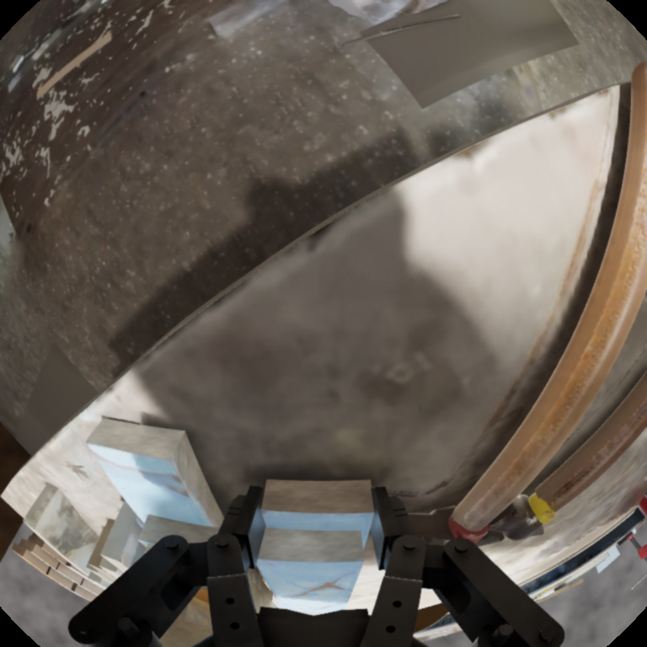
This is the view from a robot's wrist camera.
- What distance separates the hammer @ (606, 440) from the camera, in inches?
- About 4.4 inches
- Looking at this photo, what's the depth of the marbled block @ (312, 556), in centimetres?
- About 10.6 centimetres
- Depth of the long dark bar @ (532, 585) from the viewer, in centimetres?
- About 32.5 centimetres
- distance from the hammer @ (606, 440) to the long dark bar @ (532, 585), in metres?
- About 0.572 metres
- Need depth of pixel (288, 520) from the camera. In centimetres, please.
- About 11.5 centimetres
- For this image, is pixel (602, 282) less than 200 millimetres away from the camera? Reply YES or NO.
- YES
